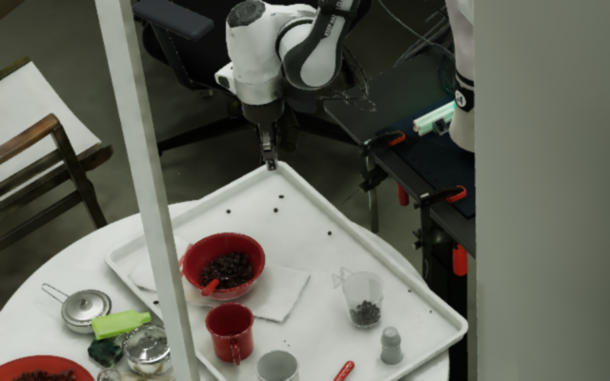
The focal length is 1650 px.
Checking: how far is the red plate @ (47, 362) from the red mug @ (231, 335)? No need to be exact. 1 foot
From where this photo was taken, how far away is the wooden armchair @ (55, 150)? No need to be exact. 13 feet
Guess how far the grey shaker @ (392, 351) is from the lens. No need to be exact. 10 feet
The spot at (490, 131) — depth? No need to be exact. 5 feet
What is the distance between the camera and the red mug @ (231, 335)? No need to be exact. 10 feet
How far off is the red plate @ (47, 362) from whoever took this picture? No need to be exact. 10 feet
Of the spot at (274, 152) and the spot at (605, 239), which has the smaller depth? the spot at (605, 239)
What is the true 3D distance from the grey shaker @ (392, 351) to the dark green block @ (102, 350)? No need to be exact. 2 feet
